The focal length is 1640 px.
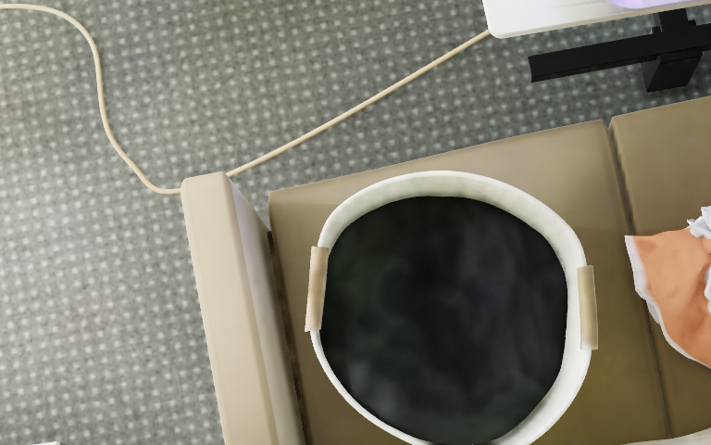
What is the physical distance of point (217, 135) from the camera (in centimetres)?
318.1

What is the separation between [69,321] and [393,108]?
744 millimetres

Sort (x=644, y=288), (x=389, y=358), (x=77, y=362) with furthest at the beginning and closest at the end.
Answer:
(x=77, y=362) → (x=644, y=288) → (x=389, y=358)

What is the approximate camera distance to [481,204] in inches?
96.10

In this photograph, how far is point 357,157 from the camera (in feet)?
10.36

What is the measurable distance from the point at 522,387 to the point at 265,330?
0.42 metres

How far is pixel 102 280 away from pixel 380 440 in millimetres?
751

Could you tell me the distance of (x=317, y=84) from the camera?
3187mm

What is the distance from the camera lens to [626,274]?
2.67 m

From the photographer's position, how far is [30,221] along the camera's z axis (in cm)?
317.5

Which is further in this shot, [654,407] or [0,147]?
[0,147]

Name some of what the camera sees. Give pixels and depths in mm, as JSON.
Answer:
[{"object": "black cloth", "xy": [412, 336], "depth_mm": 2327}]

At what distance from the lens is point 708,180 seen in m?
2.68

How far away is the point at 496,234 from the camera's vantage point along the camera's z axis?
2406 millimetres

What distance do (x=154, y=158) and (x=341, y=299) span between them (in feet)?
3.06

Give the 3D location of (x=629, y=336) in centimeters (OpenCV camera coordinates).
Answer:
(44.5, 18.5, 266.5)

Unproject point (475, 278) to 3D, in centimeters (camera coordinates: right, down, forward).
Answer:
(17.4, 8.2, 238.3)

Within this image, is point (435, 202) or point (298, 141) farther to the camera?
point (298, 141)
